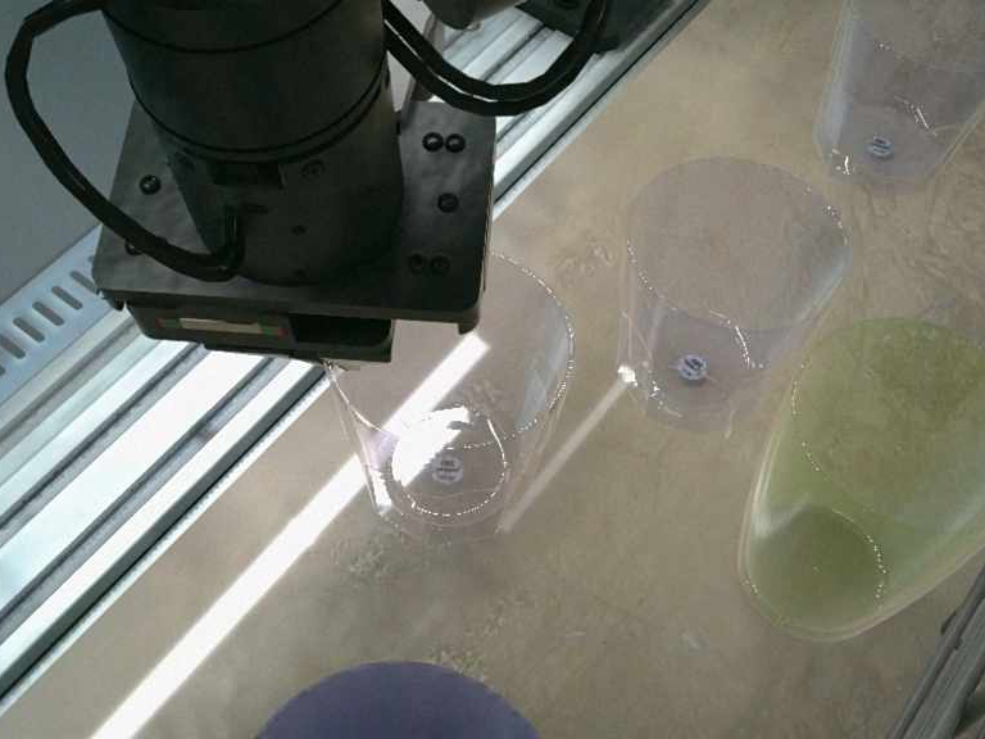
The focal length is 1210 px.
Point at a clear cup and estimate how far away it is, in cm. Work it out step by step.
Pixel: (711, 309)
Edge pixels: (632, 397), (790, 173)
Size in pixels = √((790 - 632)² + (397 - 173)²) = 274 px
True size ≈ 10.9 cm
Distance from the camera = focal length · true size / size in pixels = 1210 · 10.9 / 274 = 48.1 cm
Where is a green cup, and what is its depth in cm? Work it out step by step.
Pixel: (841, 508)
Edge pixels: (786, 391), (960, 565)
Size in pixels = √((960 - 786)² + (565 - 391)²) = 246 px
True size ≈ 7.4 cm
Distance from the camera = focal length · true size / size in pixels = 1210 · 7.4 / 246 = 36.4 cm
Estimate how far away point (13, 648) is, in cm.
44.7
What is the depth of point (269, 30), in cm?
22.5
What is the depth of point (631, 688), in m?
0.44
